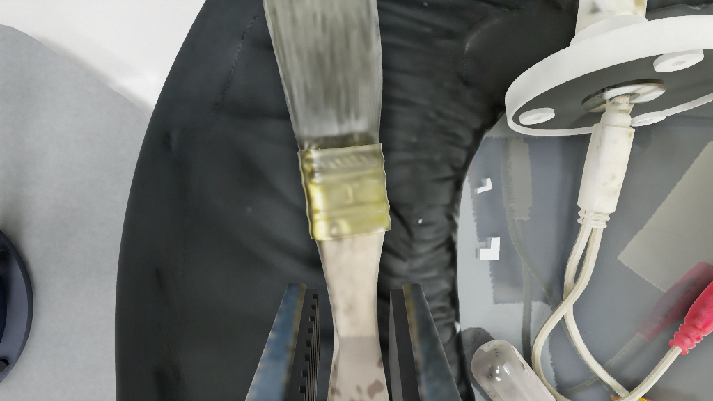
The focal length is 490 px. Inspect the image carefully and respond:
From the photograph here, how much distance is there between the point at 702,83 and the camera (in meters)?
0.140

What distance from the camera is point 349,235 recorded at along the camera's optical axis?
12.0 centimetres

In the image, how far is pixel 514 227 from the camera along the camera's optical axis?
0.173 meters

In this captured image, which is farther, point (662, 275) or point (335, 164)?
point (662, 275)

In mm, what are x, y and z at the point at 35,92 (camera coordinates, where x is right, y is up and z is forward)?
(-302, 101, 463)

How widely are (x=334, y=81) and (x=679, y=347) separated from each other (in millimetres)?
157

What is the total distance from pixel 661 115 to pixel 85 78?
0.483m

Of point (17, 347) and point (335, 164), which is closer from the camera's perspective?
point (335, 164)

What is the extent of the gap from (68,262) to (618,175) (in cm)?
48.4

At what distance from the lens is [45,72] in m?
0.465

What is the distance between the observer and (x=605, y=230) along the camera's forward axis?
0.593 feet

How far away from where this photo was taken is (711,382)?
0.191 metres

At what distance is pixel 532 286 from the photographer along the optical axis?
0.174m

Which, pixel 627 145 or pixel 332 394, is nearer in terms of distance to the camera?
pixel 332 394

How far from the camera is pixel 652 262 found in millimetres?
185

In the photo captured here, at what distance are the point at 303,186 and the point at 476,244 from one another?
0.074 m

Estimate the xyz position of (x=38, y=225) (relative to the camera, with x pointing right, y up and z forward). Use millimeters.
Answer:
(-300, -24, 464)
